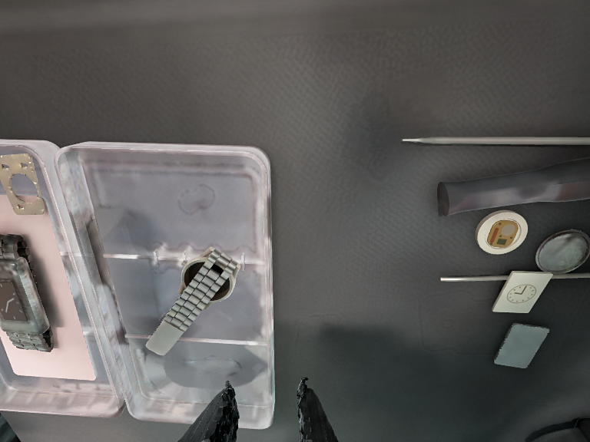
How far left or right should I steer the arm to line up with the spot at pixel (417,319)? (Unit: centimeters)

7.7cm to the right

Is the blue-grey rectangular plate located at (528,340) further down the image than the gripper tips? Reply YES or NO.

NO

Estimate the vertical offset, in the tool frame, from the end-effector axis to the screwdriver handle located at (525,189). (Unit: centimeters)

6.9cm up

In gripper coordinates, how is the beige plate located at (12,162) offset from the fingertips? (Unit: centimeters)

12.2cm to the left, 7.6cm up, 6.1cm forward

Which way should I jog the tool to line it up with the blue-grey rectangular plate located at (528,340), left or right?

right

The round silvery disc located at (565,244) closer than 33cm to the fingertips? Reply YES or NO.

YES

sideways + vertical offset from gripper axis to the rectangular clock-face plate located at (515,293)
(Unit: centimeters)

12.0cm to the right, 1.2cm up

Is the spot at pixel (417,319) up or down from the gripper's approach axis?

down

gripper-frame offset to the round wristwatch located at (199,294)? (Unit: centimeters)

4.0cm to the left, 1.0cm up, 5.4cm forward

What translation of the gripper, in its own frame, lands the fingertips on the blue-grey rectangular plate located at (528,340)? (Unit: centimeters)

13.7cm to the right, 2.0cm down, 5.6cm forward

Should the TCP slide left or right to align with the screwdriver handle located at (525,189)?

right

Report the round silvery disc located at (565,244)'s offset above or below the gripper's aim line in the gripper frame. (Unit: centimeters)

3.9cm up

